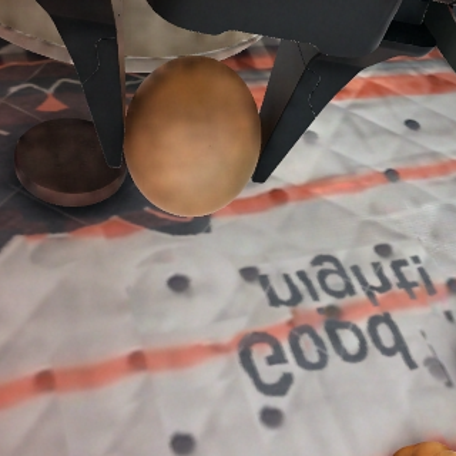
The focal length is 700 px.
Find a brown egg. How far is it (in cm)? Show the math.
Pixel: (183, 100)
Endpoints: (192, 55), (192, 216)
Span in pixels = 216 - 55 = 161 px
Actual span: about 5.1 cm
Depth = focal length * actual span / span in pixels = 700 * 5.1 / 161 = 22.2 cm
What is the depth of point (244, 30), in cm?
12.9
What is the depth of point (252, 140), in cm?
21.9
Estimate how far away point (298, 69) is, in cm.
21.1
